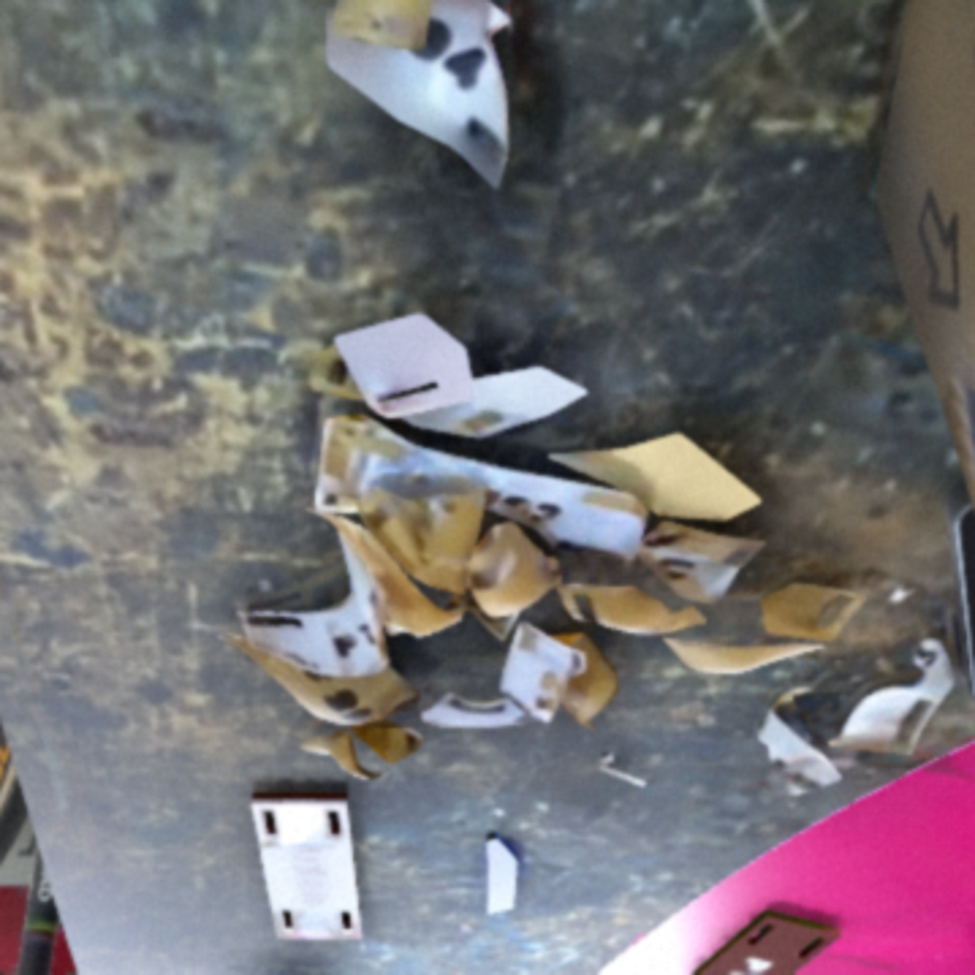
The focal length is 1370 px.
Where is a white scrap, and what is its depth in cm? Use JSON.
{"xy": [452, 712], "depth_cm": 36.4}
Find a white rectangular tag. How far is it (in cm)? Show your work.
Location: (308, 826)
Endpoints: (266, 876), (352, 866)
Size in the image = sqrt((352 - 266)^2 + (876 - 866)^2) = 87 px
Real size ≈ 2.8 cm
Distance from the camera = focal length * real size / size in the image = 1370 * 2.8 / 87 = 44.1 cm
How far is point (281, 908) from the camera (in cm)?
44.9
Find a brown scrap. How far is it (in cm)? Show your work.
Location: (425, 528)
Endpoints: (364, 523), (474, 545)
Size in the image = sqrt((474 - 364)^2 + (545 - 523)^2) = 112 px
Real size ≈ 2.7 cm
Distance from the camera = focal length * real size / size in the image = 1370 * 2.7 / 112 = 33.0 cm
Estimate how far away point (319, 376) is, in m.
0.301
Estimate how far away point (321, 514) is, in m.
0.325
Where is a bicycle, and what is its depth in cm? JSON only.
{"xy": [1, 799], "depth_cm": 150.8}
